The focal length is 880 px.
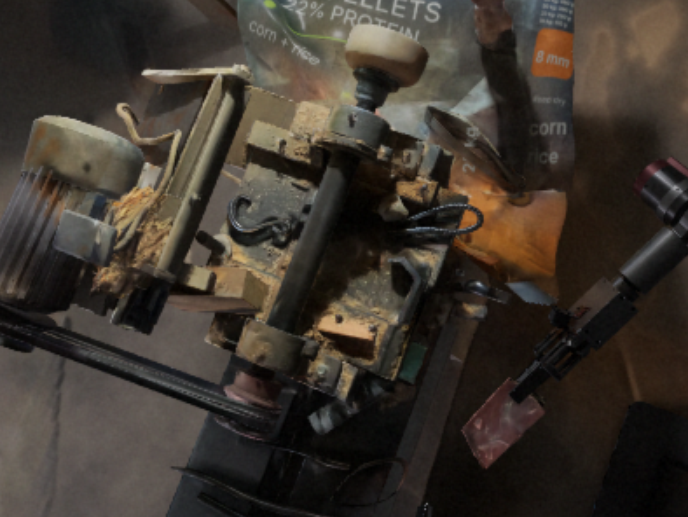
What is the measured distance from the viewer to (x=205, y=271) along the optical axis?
128.2 cm

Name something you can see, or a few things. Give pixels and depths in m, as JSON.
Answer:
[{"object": "thick metal cylinder", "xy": [322, 208], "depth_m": 1.344}, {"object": "reddish rectangular slab", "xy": [502, 413], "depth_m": 1.292}, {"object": "cream rounded disc", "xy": [374, 39], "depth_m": 1.321}, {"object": "workshop machine", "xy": [351, 259], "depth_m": 1.423}, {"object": "orange bag", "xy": [528, 266], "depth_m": 1.625}]

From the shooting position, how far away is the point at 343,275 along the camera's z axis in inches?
56.00

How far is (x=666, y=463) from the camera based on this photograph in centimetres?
233.3

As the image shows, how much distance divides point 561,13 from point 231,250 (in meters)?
0.728

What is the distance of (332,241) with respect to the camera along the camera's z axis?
1.435 m

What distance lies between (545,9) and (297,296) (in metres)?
0.708

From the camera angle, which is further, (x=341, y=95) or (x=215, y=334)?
(x=341, y=95)

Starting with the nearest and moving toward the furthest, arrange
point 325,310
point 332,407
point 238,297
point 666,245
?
point 666,245, point 238,297, point 325,310, point 332,407

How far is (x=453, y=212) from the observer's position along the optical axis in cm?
140.1

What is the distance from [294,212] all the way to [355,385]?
298mm

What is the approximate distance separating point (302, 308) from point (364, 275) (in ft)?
0.408

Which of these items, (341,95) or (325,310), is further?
(341,95)

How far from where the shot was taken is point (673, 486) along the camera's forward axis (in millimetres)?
2131

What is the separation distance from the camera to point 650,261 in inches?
47.87

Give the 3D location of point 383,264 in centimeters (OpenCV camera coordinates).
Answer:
(6.3, 0.9, 141.1)

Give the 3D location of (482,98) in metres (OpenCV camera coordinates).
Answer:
(0.264, -0.304, 1.667)

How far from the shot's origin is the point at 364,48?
1.327 m
